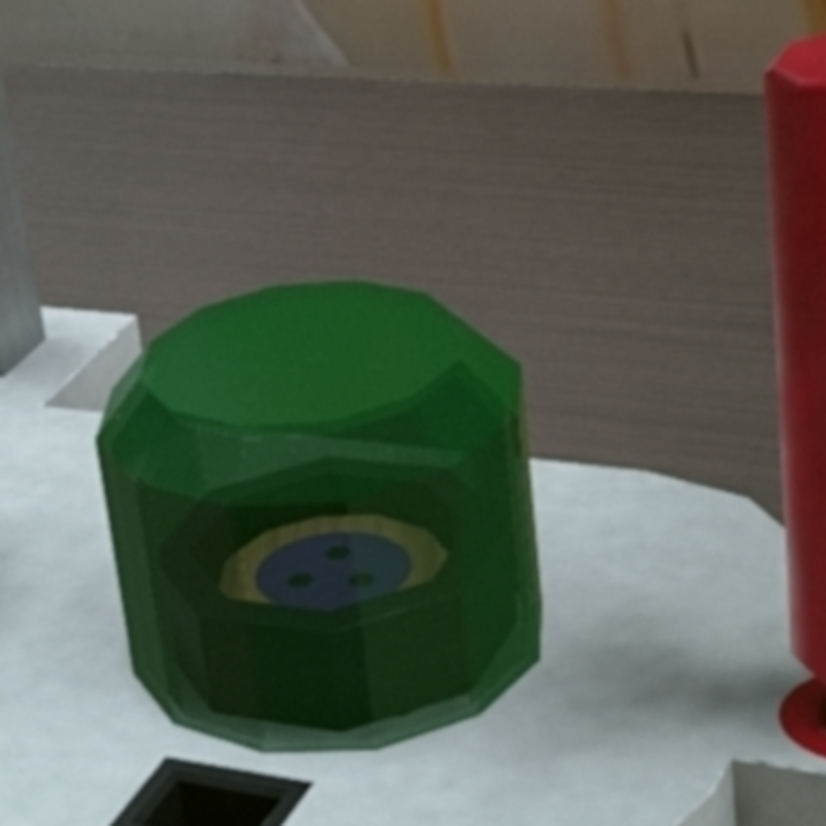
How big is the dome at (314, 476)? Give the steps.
True size ≈ 6.6 cm
Edge pixels: (297, 283), (339, 750)
Size in the image = √((339 − 297)² + (750 − 283)²) = 469 px
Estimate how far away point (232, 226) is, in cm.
70.8
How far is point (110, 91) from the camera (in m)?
0.809
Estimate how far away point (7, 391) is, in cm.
49.4
